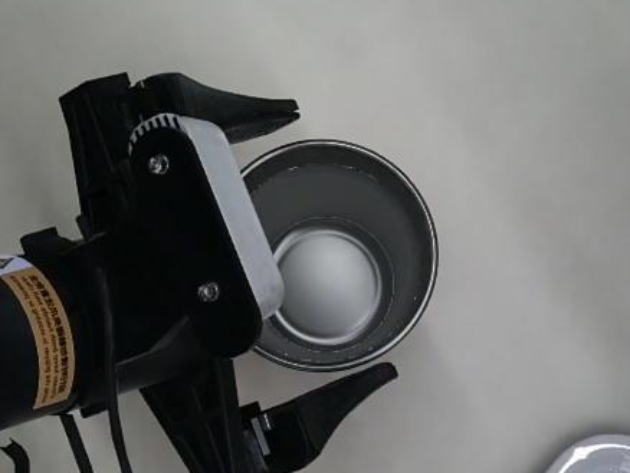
What's the camera depth reading for point 202,99? No need to be exact.
Answer:
35 inches.
How far away does point 432,365 sit from the point where this was shot? No need to be exact.
Answer:
42 inches.
How far from the camera would you say point 318,78 is? No need to be exact.
Answer:
43 inches.
How far into the scene is point 417,403, counting from the camera? No need to be exact.
Answer:
42 inches.
depth check: point 203,217 vs point 170,56, which is farther
Answer:
Point 170,56.
Between point 318,78 and point 203,217, what's the distance? No need to be exact.
Answer:
12 inches.
